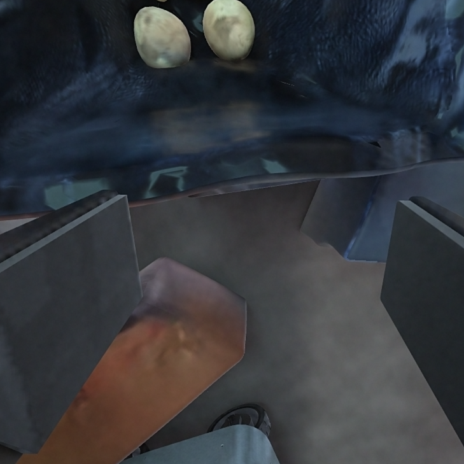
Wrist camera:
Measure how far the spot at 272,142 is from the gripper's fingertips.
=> approx. 11.5 cm
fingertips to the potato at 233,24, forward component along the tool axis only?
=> approx. 25.6 cm
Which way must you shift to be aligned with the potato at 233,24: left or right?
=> left
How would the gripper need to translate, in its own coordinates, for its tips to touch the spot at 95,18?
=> left by 12.6 cm, up by 9.2 cm, forward by 23.4 cm
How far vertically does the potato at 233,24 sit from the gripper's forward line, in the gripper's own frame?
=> up by 9.2 cm
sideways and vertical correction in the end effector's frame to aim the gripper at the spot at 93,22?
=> left by 12.6 cm, up by 8.9 cm
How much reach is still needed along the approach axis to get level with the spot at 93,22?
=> approx. 23.1 cm
